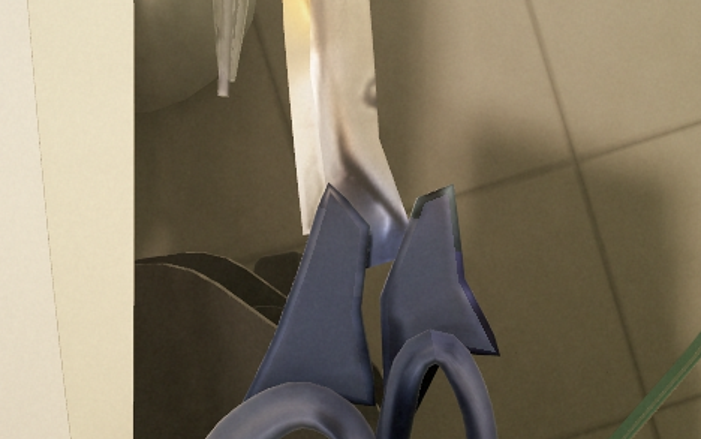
The actual distance between the spot at pixel (116, 399) and the blue handled scissors at (330, 345) is close to 0.052 metres.
The actual distance between the spot at pixel (315, 222) and the spot at pixel (47, 30) is close to 0.071 metres.
The actual distance between the spot at pixel (304, 191) and the spot at pixel (116, 38) is close to 0.052 metres.
